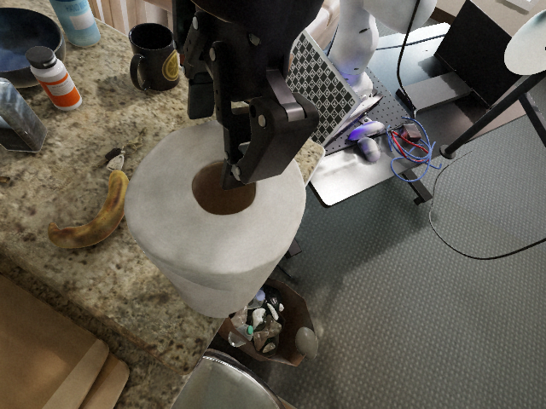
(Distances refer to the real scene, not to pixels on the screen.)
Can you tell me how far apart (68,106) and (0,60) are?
188 mm

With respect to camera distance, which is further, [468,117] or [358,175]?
[468,117]

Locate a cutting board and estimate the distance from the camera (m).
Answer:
[107, 382], 0.458 m

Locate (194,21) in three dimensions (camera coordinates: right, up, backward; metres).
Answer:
(-0.042, 0.098, -0.153)

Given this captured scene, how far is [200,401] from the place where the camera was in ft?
2.098

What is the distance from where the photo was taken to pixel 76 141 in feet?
1.735

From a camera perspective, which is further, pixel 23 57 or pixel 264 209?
pixel 23 57

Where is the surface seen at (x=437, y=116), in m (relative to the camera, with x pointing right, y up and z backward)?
(0.629, 0.338, -1.087)

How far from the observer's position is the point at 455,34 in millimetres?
1128

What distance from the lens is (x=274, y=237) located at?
21.1 centimetres

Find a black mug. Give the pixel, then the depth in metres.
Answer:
[153, 48], 0.607 metres

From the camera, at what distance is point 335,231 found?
1648mm

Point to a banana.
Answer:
(115, 198)

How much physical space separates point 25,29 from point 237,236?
728mm

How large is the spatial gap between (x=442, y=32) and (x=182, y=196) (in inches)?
65.39

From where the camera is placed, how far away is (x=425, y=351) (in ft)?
4.709

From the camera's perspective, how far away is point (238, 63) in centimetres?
14.0

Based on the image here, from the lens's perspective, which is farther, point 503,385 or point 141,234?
point 503,385

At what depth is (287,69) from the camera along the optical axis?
0.138 metres

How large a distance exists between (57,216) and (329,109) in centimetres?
67.7
